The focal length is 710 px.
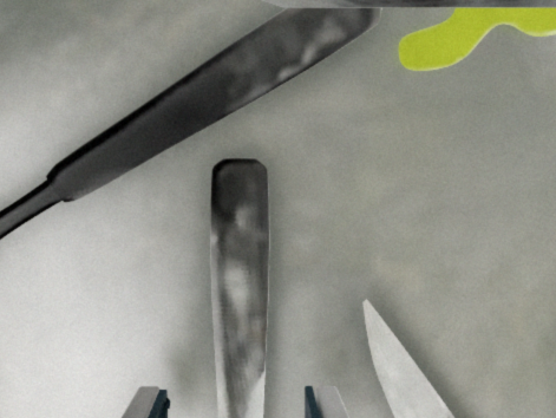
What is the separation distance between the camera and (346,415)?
0.178 meters

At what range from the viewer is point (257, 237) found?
0.637 ft

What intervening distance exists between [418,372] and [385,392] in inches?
0.44

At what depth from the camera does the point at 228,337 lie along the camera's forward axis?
7.82 inches

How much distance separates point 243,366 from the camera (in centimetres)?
20.0

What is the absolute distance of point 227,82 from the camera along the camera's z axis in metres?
0.186

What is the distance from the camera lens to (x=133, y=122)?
0.187m

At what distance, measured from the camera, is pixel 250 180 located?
19.2 cm

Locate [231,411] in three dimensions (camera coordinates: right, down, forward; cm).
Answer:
(-1.3, 5.8, 20.3)

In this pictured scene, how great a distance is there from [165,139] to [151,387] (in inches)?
2.72

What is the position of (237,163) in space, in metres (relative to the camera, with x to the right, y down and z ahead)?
(-0.011, -0.012, 0.192)

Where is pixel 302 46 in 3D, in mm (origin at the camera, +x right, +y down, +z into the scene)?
(6, -42, 185)

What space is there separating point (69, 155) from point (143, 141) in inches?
0.84

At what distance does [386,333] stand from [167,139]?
0.082 meters

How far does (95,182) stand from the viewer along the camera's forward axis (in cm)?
19.1

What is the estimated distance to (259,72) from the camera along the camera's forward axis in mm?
186
